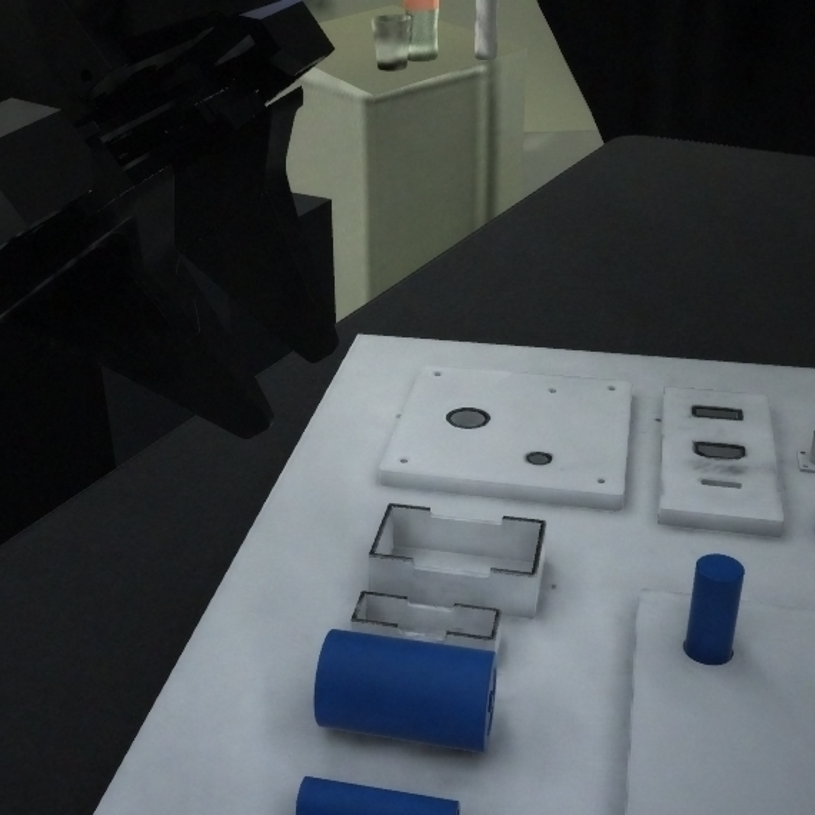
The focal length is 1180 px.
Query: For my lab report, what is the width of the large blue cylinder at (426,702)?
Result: ~33 millimetres
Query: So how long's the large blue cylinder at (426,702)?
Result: ~60 millimetres
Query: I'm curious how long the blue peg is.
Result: ~40 millimetres
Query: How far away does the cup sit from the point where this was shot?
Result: ~2046 millimetres
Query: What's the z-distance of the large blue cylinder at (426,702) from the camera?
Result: ~388 millimetres
